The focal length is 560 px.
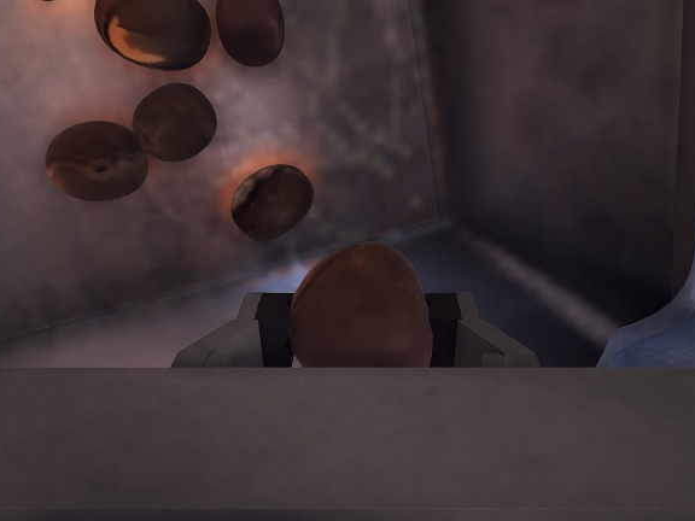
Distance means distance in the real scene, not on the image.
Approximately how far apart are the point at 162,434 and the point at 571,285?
0.708 ft

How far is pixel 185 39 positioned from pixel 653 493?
10.86 inches

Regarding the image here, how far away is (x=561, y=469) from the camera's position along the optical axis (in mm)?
97

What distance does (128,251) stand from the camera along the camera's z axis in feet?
1.132

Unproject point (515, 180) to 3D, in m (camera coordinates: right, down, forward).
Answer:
(0.089, -0.042, 0.289)

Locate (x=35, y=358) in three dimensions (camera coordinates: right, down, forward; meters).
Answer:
(-0.180, 0.057, 0.330)

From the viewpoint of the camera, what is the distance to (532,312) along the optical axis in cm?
27.5

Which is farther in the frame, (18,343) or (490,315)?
(18,343)

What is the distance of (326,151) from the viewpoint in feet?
1.167

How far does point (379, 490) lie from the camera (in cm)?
9.5

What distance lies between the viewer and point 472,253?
1.142 ft

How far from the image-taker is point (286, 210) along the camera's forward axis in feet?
1.046

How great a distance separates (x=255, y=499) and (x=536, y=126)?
219mm

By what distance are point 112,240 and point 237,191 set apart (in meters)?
0.083

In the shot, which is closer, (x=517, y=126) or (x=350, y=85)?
(x=517, y=126)

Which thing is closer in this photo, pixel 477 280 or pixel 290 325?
pixel 290 325

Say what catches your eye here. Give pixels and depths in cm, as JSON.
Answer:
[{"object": "brown oval food", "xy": [101, 146], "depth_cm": 28.9}]

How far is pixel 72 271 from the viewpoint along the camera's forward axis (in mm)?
341
